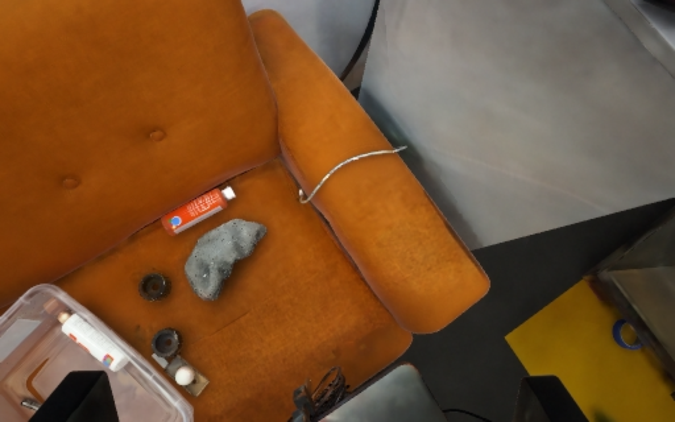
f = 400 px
> Gripper-frame vertical error to the point at (x=650, y=28)? (Unit: millimetres) Count down as positive.
-93
> Gripper-frame vertical error to the point at (x=640, y=99)? (Unit: millimetres) Count down as positive.
-33
> do i go right to grab the point at (x=640, y=99)? (yes/no)
Yes
> side-to-side offset of the point at (x=650, y=28) from fingertips
(Unit: millimetres) Positive means left.
-264
> how far till the fingertips are even with the point at (x=650, y=28)
(Unit: millimetres)
289
> how far do the fingers have to go forward to get to the point at (x=640, y=99)
(Unit: millimetres)
315
